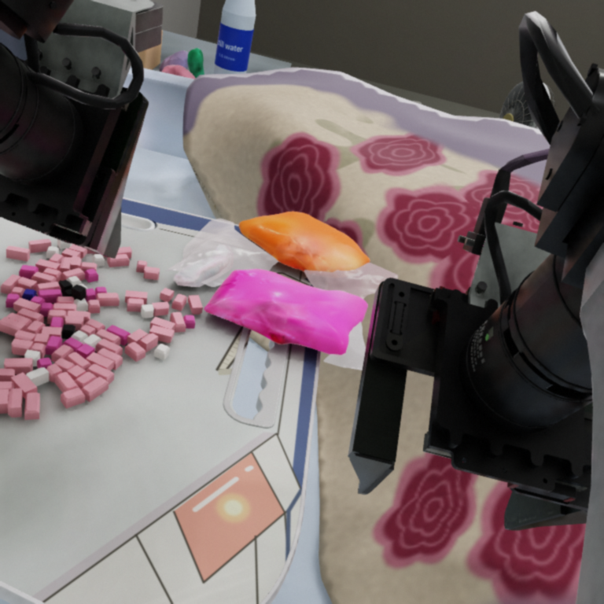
- For the point at x=216, y=575 and the point at x=224, y=368, which is farther from the camera?
- The point at x=224, y=368.
- Checking: how far is the point at x=523, y=336 from my camera right now in centimeters?
- 25.5 centimetres.
- I'm wondering how far the translucent whitish bag at x=223, y=257 is from the pink bag at x=281, y=317. Use centimeters.
- 9.8 centimetres.
- From this vantage point, how far off is the pink bag at x=281, y=317 in centimeters?
- 48.3 centimetres.
- Is the point at x=543, y=189 more remote from the camera than the translucent whitish bag at x=223, y=257?
- No.
- Compare the depth of the point at x=336, y=522 and the point at x=342, y=299. Which is farther?
- The point at x=336, y=522.
- Between the point at x=523, y=336 and the point at x=543, y=189, how far is it in centimeters?
- 7.9 centimetres.
